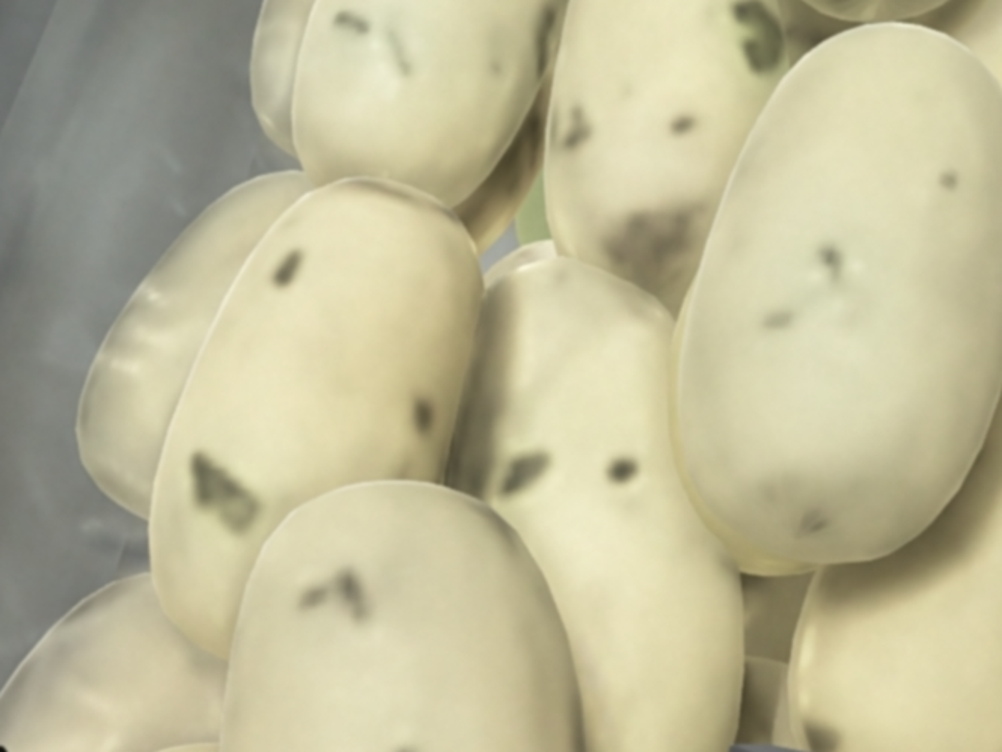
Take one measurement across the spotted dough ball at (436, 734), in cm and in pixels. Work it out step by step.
Real span ~ 3.0 cm
Edge pixels: (219, 734), (586, 734)
Apparent span = 586 - 219 = 367 px
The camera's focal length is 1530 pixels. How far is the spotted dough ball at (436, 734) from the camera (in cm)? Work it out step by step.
Distance = focal length * real span / apparent span = 1530 * 3.0 / 367 = 12.5 cm
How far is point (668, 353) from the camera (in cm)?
16.7
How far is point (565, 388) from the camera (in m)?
0.161
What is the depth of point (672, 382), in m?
0.163
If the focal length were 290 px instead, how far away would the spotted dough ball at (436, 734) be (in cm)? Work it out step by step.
Distance = focal length * real span / apparent span = 290 * 3.0 / 367 = 2.4 cm
